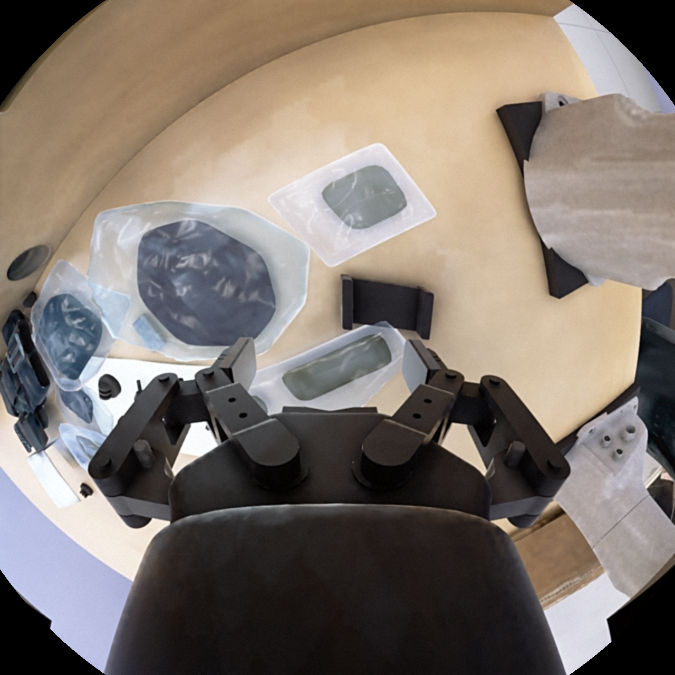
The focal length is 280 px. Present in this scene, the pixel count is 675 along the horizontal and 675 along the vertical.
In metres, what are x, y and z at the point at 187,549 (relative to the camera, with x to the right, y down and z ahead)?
(-0.018, 0.025, 0.023)

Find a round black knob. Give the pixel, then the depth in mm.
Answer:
[107,392], 211 mm

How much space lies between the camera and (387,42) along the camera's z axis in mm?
128

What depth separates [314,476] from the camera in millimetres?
62

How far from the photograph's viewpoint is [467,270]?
7.93 inches

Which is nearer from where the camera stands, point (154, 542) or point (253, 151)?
point (154, 542)

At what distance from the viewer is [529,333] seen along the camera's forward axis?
8.87 inches

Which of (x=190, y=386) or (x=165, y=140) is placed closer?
(x=190, y=386)

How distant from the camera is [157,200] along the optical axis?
0.169 m

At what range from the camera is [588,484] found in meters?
0.233

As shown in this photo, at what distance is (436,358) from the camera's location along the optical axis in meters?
0.133

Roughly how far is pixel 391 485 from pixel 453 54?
281 mm

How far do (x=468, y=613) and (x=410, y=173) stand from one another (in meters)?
0.216

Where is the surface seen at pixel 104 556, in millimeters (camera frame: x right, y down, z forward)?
(-730, 687, 470)

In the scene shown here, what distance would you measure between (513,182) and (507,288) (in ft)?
0.298

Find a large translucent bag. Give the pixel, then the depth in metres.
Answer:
[215,273], 0.170 metres

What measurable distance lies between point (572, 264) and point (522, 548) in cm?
51.6

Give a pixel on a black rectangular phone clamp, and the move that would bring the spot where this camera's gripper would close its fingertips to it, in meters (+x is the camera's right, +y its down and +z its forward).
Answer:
(408, 311), offset (0.057, -0.026, 0.048)

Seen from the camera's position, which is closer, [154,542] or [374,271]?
[154,542]

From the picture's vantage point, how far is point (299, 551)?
0.073 ft
